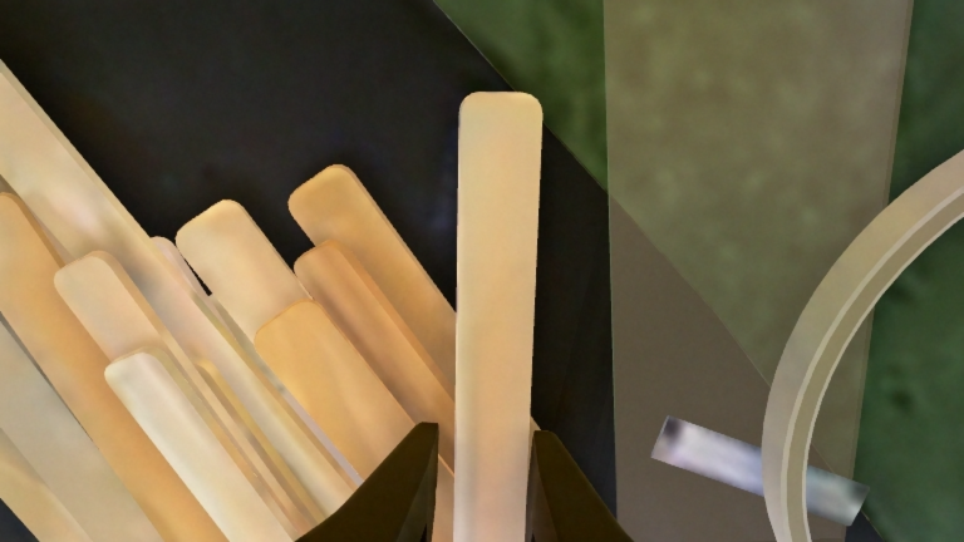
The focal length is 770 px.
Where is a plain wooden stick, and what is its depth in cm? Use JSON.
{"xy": [324, 363], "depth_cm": 11.3}
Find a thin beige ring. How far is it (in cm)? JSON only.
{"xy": [802, 360], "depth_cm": 10.1}
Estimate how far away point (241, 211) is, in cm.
10.9
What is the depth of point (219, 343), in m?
0.112
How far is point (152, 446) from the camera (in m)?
0.116
